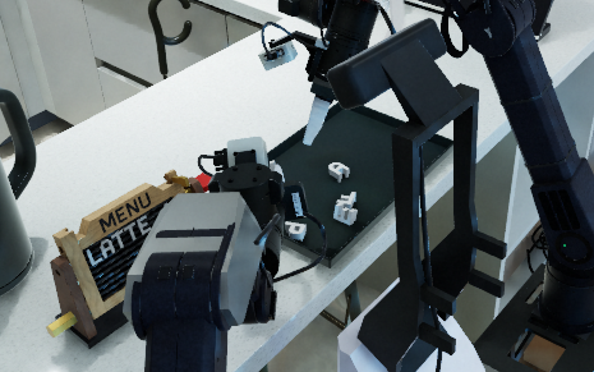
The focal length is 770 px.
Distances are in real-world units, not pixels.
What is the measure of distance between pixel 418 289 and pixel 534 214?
136.1 cm

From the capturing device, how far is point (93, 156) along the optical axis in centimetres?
132.4

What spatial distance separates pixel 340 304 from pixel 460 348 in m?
1.364

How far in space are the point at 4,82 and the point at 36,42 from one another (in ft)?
0.523

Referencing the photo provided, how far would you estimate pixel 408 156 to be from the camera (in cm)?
54.5

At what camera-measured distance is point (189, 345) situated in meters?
0.605

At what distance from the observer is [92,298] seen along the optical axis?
39.00 inches

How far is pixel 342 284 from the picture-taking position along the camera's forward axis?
3.589 ft

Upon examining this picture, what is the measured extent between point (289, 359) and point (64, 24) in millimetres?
1217

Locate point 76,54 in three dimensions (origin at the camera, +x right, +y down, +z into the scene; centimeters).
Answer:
(-66.7, -40.8, 245.9)

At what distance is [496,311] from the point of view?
188.4cm

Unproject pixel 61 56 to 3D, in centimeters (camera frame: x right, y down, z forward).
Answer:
(-72.7, -41.0, 252.6)

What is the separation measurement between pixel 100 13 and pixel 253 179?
1.584 m

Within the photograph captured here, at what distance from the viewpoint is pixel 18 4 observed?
254.4cm

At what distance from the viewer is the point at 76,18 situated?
235.1cm

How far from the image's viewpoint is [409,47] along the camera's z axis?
0.559 meters

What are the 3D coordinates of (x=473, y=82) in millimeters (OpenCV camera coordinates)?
(341, -200, 1453)

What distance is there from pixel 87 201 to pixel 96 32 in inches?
47.55
